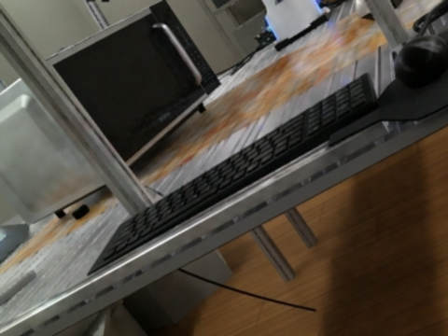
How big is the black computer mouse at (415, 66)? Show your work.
Physical span ≈ 6.1 cm
Edge pixels: (400, 82), (443, 40)
Span in the image = √((443 - 400)² + (82 - 40)²) = 60 px
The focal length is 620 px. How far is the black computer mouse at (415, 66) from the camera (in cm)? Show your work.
Depth = focal length × physical span / span in the image = 620 × 6.1 / 60 = 63.0 cm
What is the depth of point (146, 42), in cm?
134.2
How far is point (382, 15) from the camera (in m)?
0.859
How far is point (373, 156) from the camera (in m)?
0.570
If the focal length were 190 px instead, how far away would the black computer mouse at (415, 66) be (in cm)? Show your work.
Depth = focal length × physical span / span in the image = 190 × 6.1 / 60 = 19.3 cm
